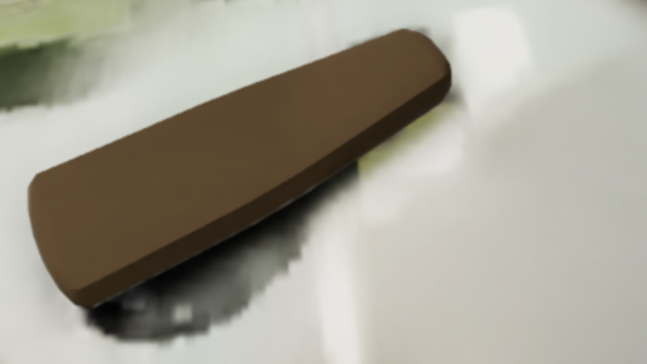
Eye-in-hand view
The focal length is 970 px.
Query: Which sits further from the lens, the brown tapered wedge located at [183, 179] or point [286, 7]?
A. the brown tapered wedge located at [183, 179] B. point [286, 7]
Result: B
Query: Can you tell how far point [639, 154] is from the camera?
A. 7.9 cm B. 20.9 cm C. 12.9 cm
Result: C
Query: what is distance between the brown tapered wedge located at [183, 179] and point [577, 133]
A. 3.3 cm B. 5.3 cm
Result: B
